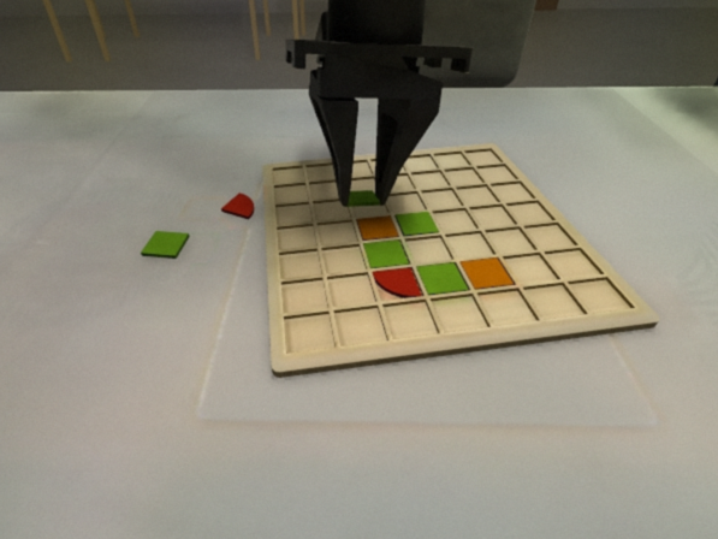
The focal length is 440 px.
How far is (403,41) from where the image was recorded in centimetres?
24.9

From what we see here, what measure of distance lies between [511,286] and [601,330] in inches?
2.08

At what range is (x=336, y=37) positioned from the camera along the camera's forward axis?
0.829ft

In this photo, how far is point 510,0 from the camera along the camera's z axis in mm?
509

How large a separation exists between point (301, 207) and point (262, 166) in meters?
0.071

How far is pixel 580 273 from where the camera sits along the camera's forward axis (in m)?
0.297

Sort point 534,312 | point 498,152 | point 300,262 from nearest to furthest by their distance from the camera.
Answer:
point 534,312
point 300,262
point 498,152

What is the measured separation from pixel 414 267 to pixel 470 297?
4.0cm

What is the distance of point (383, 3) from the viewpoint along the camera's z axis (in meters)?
0.236

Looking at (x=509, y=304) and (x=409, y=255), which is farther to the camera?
(x=409, y=255)

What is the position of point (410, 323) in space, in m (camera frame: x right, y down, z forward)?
(0.030, 0.031, 0.260)

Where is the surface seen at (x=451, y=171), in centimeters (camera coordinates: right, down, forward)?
(7.9, -8.5, 39.1)

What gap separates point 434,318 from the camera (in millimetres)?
260

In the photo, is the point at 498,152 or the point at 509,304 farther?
the point at 498,152

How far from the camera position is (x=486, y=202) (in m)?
0.356

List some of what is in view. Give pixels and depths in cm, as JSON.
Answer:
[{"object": "wooden grid board", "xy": [540, 255], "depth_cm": 30.7}]

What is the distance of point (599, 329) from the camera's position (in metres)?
0.258

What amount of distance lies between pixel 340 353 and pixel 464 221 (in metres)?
0.154
